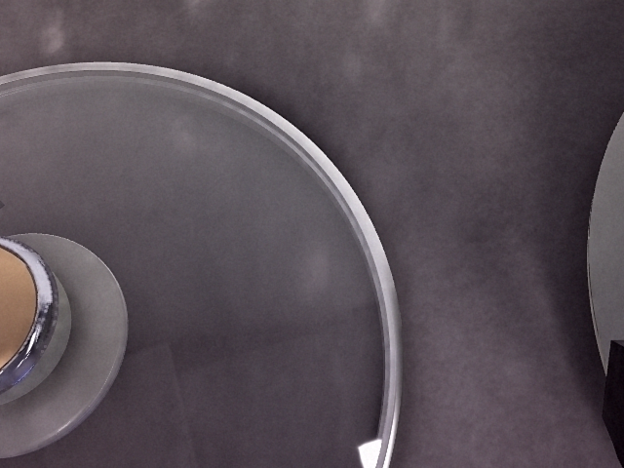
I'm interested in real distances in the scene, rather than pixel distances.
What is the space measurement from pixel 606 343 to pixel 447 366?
0.055 meters

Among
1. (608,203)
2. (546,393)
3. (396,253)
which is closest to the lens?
(608,203)

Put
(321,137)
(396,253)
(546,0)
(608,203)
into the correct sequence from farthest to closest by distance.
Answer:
1. (546,0)
2. (321,137)
3. (396,253)
4. (608,203)

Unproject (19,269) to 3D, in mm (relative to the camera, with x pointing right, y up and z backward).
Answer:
(-76, -9, -170)

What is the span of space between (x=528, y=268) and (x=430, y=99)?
0.259 feet

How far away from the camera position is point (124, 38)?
0.908 ft

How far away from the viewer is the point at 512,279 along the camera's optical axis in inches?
8.85

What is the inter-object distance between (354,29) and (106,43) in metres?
0.106

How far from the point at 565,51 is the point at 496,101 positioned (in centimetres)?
4.0

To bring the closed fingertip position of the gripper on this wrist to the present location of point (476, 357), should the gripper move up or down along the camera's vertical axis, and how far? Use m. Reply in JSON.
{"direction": "down", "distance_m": 0.023}

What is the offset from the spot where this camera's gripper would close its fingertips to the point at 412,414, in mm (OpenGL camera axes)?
(35, -40, -132)

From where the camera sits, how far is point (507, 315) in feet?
0.721

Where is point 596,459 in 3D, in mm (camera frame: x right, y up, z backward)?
(91, -72, -200)

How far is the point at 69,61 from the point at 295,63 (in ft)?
0.314

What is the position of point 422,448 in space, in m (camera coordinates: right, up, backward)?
(0.036, -0.069, -0.205)

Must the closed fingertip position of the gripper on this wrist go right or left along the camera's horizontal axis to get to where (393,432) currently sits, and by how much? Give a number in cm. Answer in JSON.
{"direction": "right", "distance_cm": 2.7}

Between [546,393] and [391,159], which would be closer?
[546,393]

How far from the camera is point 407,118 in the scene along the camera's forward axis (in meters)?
0.253

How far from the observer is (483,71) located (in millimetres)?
260

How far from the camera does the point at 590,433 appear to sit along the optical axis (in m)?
0.203

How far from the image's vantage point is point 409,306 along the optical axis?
22.3cm

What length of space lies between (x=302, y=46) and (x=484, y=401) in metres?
0.160

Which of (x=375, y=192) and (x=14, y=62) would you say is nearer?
(x=375, y=192)

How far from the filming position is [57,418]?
180 millimetres

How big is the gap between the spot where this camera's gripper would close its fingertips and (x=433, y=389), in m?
0.145

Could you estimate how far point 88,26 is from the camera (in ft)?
0.919

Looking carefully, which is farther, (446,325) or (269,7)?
(269,7)
